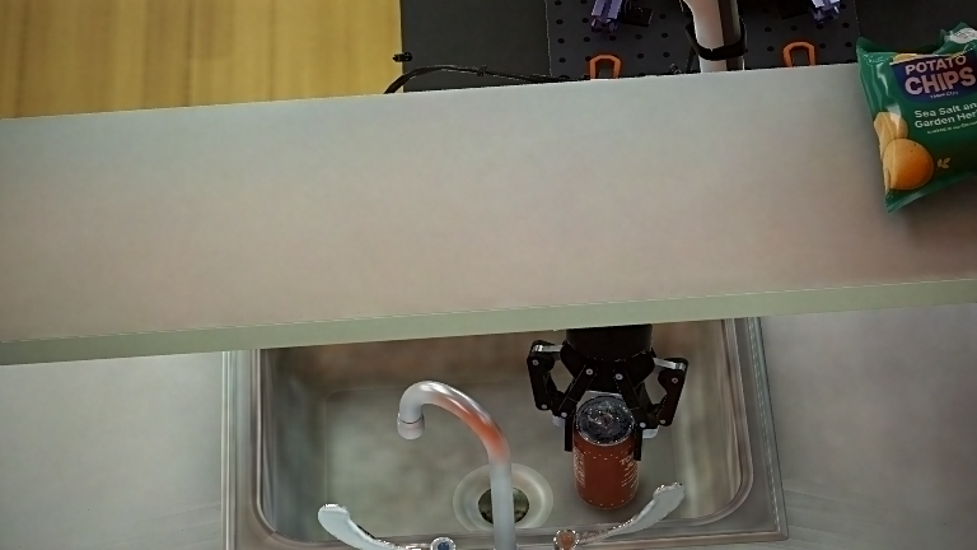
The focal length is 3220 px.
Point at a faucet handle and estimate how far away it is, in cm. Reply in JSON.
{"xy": [659, 509], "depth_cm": 265.8}
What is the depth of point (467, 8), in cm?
320.1
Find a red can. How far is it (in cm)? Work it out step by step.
Location: (613, 450)
Edges: (574, 452), (633, 452)
Span in the image = 633 - 574 = 59 px
True span ≈ 5.3 cm
Distance = focal length · true span / span in the image = 3220 · 5.3 / 59 = 289.3 cm
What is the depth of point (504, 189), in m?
2.324
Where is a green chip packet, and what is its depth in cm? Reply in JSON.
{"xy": [926, 91], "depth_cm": 230.6}
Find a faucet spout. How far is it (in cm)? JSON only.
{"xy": [436, 391], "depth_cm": 254.4}
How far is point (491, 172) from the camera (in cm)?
233.4
